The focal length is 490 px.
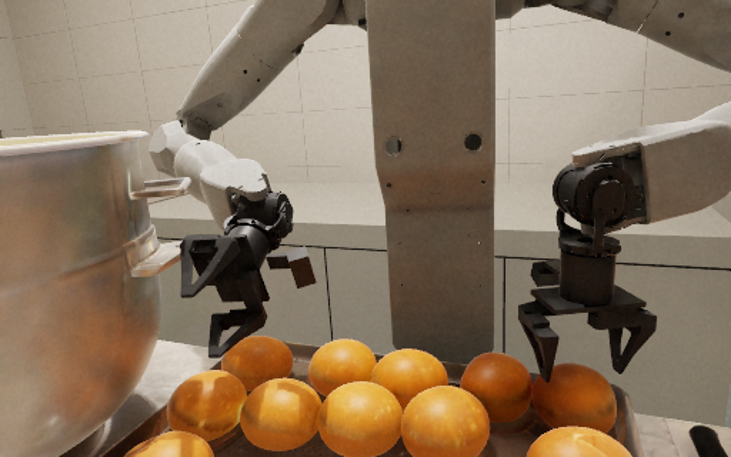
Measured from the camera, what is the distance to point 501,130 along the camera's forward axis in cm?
232.0

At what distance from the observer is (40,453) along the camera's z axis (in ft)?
1.593

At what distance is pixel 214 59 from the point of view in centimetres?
91.8

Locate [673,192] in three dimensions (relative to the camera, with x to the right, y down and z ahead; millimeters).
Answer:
(324, -38, 517)

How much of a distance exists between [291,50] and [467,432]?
0.686 meters

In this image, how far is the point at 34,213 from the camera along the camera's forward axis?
43.1 cm

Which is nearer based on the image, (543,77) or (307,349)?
(307,349)

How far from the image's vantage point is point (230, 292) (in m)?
0.632

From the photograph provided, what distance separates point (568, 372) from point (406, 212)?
366mm

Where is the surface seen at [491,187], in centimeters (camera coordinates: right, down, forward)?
(19.9, -6.4, 77.4)

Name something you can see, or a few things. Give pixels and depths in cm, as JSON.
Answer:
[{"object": "long knife", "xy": [710, 442], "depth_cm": 52.5}, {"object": "baked bun", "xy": [367, 432], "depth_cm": 54.2}]

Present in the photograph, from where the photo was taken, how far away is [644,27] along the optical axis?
725 millimetres

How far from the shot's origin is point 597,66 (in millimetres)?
2109

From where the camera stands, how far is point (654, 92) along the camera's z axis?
6.742 ft

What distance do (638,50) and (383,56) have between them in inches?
70.22

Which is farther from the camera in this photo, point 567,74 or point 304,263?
point 567,74

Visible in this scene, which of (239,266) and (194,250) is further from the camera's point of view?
(239,266)

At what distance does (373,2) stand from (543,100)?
1.723 metres
